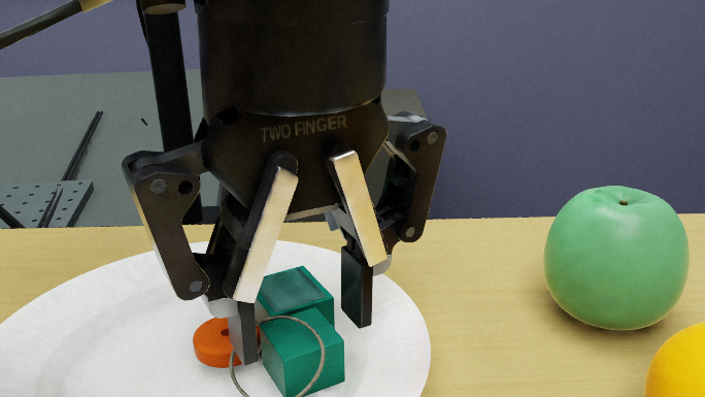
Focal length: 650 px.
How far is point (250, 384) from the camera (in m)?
0.326
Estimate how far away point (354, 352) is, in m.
0.345
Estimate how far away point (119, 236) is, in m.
0.477
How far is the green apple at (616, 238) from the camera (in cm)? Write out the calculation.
Real span ~ 8.1 cm
Edge pixels: (616, 185), (616, 329)
Span in pixels = 329 - 185 = 144 px
Distance from the camera = focal length * real span / span in pixels = 650 * 8.1 / 144 = 36.6 cm
